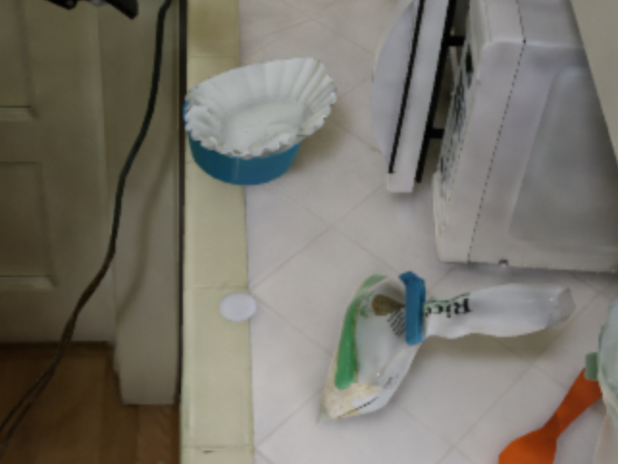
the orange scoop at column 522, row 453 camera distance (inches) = 36.1
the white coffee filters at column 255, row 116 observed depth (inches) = 43.2
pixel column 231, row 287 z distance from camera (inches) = 39.6
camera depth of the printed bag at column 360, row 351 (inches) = 36.1
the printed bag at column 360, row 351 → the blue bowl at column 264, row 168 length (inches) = 8.8
